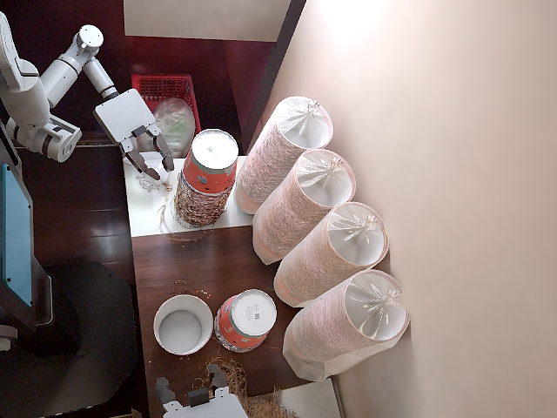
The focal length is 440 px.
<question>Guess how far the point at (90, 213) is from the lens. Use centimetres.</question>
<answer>206 cm</answer>
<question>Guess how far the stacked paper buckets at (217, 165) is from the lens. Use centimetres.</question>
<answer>124 cm</answer>
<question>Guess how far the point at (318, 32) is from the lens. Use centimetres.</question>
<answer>142 cm</answer>
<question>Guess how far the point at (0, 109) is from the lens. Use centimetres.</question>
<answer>214 cm</answer>
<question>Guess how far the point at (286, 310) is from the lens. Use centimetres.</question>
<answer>149 cm</answer>
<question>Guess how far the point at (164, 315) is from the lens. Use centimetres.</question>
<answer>135 cm</answer>
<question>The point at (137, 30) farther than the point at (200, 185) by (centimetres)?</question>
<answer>29 cm</answer>
